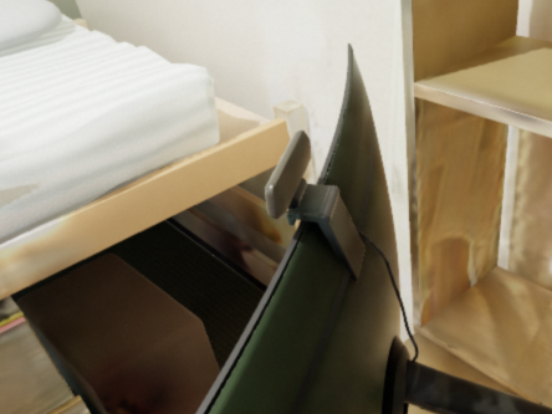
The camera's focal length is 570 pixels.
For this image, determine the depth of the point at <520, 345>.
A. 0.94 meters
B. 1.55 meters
A
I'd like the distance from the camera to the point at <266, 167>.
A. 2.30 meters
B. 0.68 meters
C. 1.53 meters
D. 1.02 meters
C
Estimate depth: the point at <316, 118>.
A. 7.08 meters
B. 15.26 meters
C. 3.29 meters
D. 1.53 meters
D
